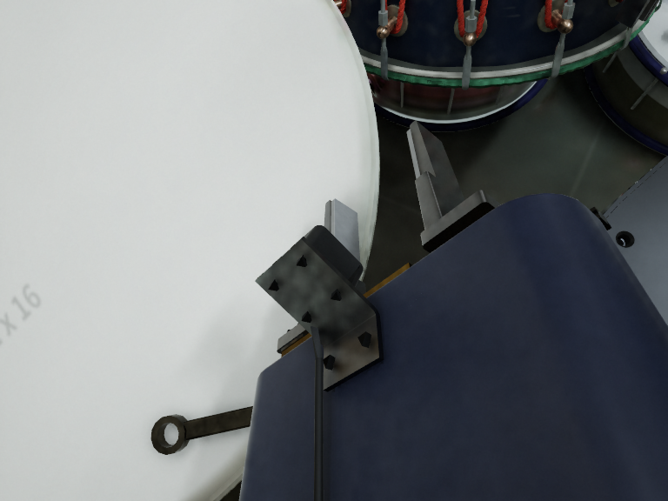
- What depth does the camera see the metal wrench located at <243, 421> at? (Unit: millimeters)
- 270 mm
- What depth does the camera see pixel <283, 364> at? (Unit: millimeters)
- 192 mm
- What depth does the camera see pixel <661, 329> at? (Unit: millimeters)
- 104 mm
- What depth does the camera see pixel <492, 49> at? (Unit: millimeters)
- 474 mm
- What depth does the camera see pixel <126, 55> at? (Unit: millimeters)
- 360 mm
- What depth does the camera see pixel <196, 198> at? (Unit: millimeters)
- 318 mm
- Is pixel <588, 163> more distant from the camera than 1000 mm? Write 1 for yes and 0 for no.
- 0
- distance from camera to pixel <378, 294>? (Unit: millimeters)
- 162 mm
